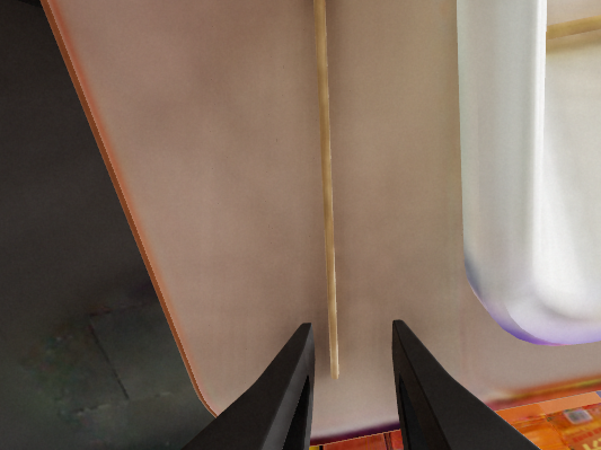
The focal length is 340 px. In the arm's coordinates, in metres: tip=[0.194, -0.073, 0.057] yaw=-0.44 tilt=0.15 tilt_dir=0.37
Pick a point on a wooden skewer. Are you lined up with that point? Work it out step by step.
Wooden skewer: pixel (319, 2)
Going straight down, the gripper lands at: (349, 314)
Gap right in the image ≈ -0.005 m
Gap up in the image ≈ 0.092 m
Image right, in the arm's axes = (cos(yaw), sin(yaw)) = (cos(-0.44), sin(-0.44)) = (0.905, -0.426)
Image up, in the arm's axes = (-sin(yaw), cos(yaw)) = (0.426, 0.905)
Move = gap right * image right + gap up * image up = -0.005 * (0.905, -0.426) + 0.092 * (0.426, 0.905) = (0.035, 0.085) m
New position = tip + move = (0.194, -0.073) + (0.035, 0.085) = (0.229, 0.012) m
Length of the move = sqrt(0.035^2 + 0.085^2) = 0.092 m
Lined up (within 0.02 m)? 0.092 >= 0.02, so no
